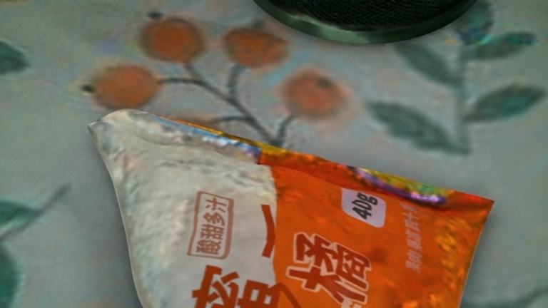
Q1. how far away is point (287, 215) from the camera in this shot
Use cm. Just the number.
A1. 55.8

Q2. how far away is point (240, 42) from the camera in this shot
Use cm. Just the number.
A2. 64.6

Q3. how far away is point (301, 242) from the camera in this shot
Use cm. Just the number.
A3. 55.0

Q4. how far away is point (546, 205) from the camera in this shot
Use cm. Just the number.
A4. 60.0

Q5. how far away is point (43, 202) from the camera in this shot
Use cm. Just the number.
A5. 59.8

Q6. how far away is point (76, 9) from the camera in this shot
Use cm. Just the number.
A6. 65.5

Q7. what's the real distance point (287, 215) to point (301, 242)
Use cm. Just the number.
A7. 1.1

